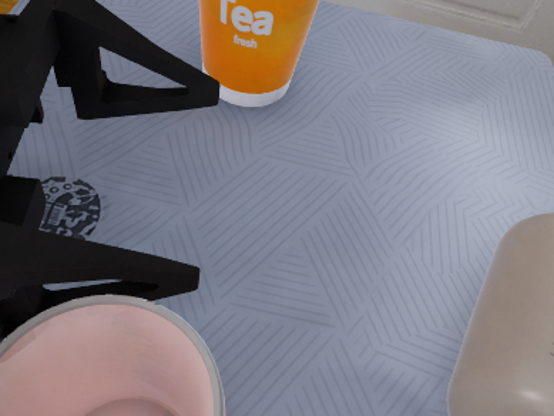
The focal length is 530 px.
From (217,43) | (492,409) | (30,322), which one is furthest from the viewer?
(217,43)

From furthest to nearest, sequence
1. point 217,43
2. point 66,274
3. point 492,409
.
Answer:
point 217,43, point 492,409, point 66,274

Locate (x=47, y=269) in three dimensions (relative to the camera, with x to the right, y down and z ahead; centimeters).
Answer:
(-7.3, 2.0, 17.0)

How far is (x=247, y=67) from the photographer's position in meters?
0.31

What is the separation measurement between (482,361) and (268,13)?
0.651ft

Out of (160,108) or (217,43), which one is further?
(217,43)

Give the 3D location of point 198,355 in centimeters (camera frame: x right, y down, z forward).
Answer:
(-2.2, 4.1, 14.8)

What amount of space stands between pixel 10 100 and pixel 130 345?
103 millimetres

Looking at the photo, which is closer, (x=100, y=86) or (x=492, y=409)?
(x=492, y=409)

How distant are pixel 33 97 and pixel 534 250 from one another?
0.745 ft

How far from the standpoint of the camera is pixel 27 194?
0.750ft

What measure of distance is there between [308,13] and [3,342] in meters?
0.23

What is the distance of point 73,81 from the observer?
0.851 feet

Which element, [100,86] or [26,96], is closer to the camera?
[26,96]

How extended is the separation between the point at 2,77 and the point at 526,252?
0.764ft

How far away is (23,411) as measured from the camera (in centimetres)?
16.4

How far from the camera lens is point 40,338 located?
149mm

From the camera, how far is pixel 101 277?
18.5 cm

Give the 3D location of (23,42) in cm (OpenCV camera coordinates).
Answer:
(-10.3, -6.8, 21.5)

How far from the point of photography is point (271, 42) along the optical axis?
0.30 meters

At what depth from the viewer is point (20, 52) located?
0.21 metres

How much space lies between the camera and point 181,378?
0.18 m

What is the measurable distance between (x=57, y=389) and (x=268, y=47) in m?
0.21
